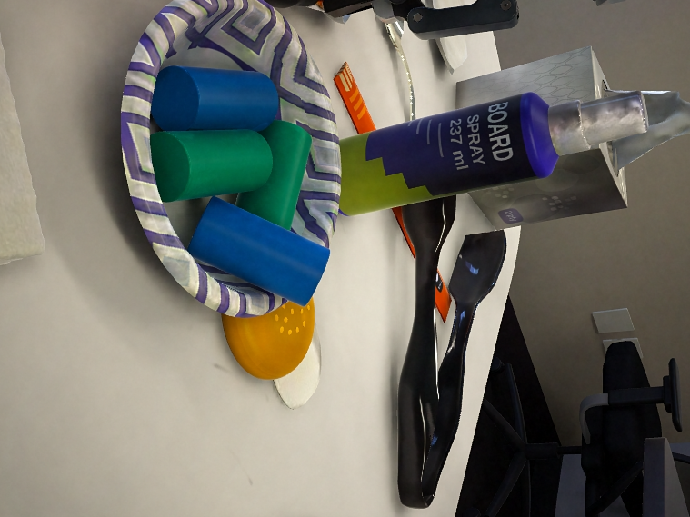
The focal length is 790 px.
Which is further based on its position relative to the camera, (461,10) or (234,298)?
(461,10)

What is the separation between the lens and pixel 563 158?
2.250ft

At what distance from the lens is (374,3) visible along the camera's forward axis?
1.452 feet

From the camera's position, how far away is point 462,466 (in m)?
0.637

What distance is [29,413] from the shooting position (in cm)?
28.4

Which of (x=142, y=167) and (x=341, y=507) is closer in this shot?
(x=142, y=167)

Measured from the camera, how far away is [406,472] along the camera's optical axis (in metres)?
0.524

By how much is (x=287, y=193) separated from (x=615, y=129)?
18.7 cm

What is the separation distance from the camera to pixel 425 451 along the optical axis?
525 millimetres

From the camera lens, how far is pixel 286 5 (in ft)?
1.541

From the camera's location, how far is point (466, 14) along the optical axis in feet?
1.396

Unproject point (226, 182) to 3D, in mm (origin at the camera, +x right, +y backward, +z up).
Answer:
(-52, -347, 33)

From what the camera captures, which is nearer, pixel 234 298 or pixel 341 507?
pixel 234 298

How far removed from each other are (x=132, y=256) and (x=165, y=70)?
0.270 ft

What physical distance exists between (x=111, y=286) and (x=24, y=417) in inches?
2.66

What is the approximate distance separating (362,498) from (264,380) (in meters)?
0.122

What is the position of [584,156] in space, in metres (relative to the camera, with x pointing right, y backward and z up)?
(0.205, -0.679, 0.087)

